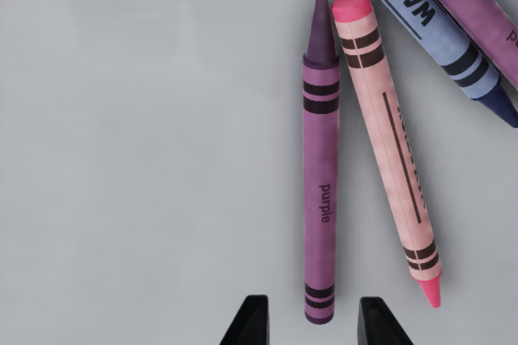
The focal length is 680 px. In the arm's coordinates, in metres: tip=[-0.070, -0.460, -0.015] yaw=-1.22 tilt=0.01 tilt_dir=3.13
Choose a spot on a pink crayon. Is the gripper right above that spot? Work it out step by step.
Pink crayon: pixel (418, 244)
Where the gripper would land: (311, 201)
Error right in the picture ≈ 0.027 m
Error up in the picture ≈ -0.013 m
Picture right, in the arm's axes = (cos(yaw), sin(yaw)) = (cos(-1.22), sin(-1.22)) = (0.344, -0.939)
Picture up, in the arm's axes = (-sin(yaw), cos(yaw)) = (0.939, 0.344)
Move = error right · picture right + error up · picture up = 0.027 · (0.344, -0.939) + (-0.013) · (0.939, 0.344) = (-0.003, -0.030) m
Target = tip + move = (-0.070, -0.460) + (-0.003, -0.030) = (-0.073, -0.490) m
Length of the move = √((-0.003)² + (-0.030)²) = 0.030 m
Lined up (within 0.02 m)? 0.030 ≥ 0.02, so no
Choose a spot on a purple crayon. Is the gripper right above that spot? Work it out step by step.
Purple crayon: pixel (318, 150)
Where the gripper would land: (311, 201)
Error right in the picture ≈ 0.001 m
Error up in the picture ≈ 0.015 m
Picture right, in the arm's axes = (cos(yaw), sin(yaw)) = (cos(-1.22), sin(-1.22)) = (0.344, -0.939)
Picture up, in the arm's axes = (-sin(yaw), cos(yaw)) = (0.939, 0.344)
Move = error right · picture right + error up · picture up = 0.001 · (0.344, -0.939) + 0.015 · (0.939, 0.344) = (0.014, 0.004) m
Target = tip + move = (-0.070, -0.460) + (0.014, 0.004) = (-0.056, -0.456) m
Length of the move = √(0.014² + 0.004²) = 0.015 m
Lined up (within 0.02 m)? 0.015 < 0.02, so yes
